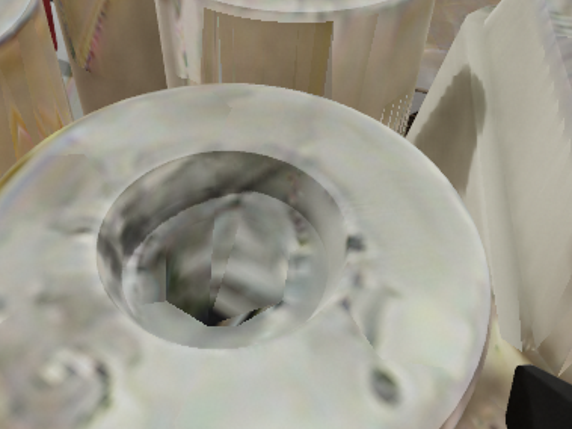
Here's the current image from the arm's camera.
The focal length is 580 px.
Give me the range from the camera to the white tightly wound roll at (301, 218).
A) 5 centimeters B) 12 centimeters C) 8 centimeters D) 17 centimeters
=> B
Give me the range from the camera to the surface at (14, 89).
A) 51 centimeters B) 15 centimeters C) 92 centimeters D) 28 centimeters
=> B
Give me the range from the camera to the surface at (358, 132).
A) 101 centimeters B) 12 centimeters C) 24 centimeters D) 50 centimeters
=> B
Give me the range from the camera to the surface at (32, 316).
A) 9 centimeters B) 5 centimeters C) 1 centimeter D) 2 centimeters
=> A
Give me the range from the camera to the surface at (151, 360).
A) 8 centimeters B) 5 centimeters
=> A
